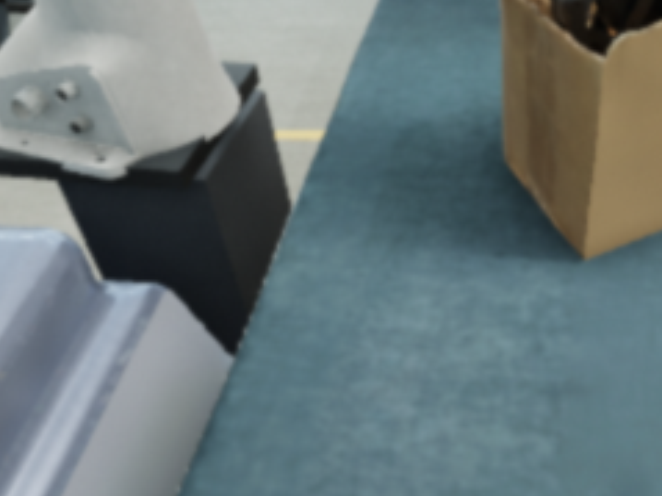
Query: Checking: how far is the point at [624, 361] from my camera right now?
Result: I'd say 49.9 cm.
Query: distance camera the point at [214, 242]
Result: It's 76.2 cm away.
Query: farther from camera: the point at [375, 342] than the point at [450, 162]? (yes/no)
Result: No.
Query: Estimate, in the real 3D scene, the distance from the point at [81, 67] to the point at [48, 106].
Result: approx 6.5 cm
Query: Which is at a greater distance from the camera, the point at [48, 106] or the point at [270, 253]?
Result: The point at [270, 253].
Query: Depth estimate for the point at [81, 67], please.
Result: Its depth is about 67.9 cm.
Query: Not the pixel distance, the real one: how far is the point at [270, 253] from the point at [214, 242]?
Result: 10.3 cm or so.
